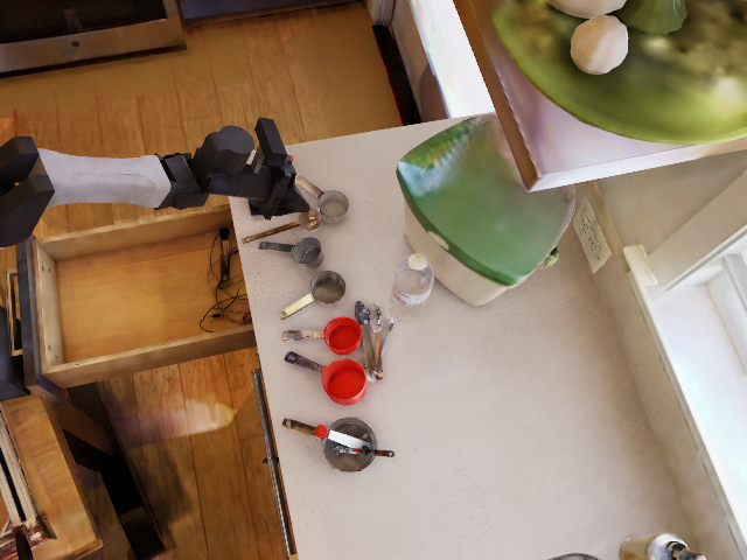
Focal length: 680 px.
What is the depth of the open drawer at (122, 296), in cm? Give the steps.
True size ≈ 28.4 cm
Edge pixels: (109, 225), (137, 371)
Size in the image = √((137 − 109)² + (371 − 225)²) = 149 px
Depth = focal length × true size ÷ size in the image = 680 × 28.4 ÷ 149 = 129.6 cm
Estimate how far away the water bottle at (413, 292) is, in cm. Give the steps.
True size ≈ 6.2 cm
Edge pixels: (391, 287), (428, 296)
Size in the image = √((428 − 391)² + (296 − 287)²) = 38 px
Depth = focal length × true size ÷ size in the image = 680 × 6.2 ÷ 38 = 110.9 cm
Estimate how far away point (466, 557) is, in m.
1.06
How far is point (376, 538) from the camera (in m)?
1.06
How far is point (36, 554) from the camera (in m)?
1.16
